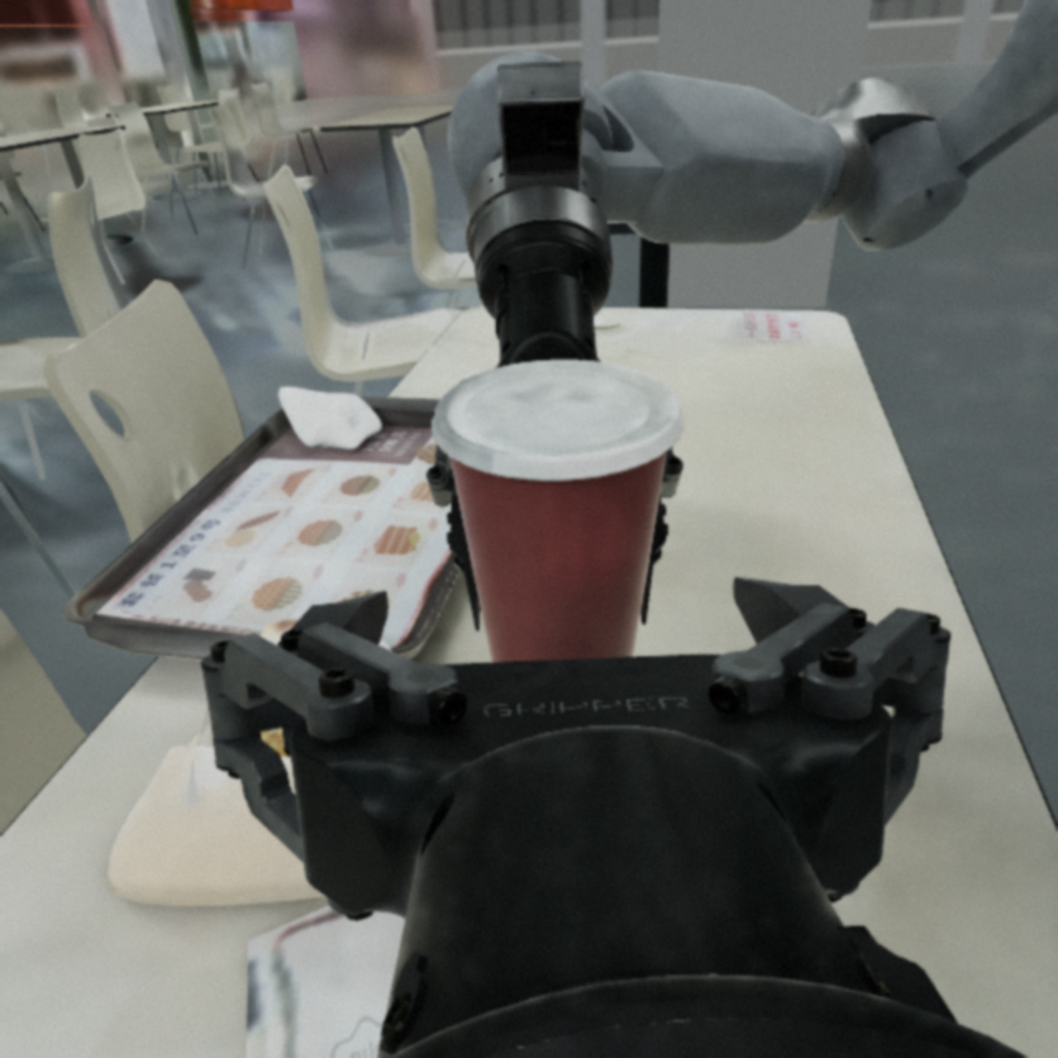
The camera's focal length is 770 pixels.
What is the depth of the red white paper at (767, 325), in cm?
107.4
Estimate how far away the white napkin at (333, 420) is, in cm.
85.0
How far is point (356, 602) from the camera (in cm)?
19.1
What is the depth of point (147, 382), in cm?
96.1
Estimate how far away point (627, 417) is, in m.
0.267
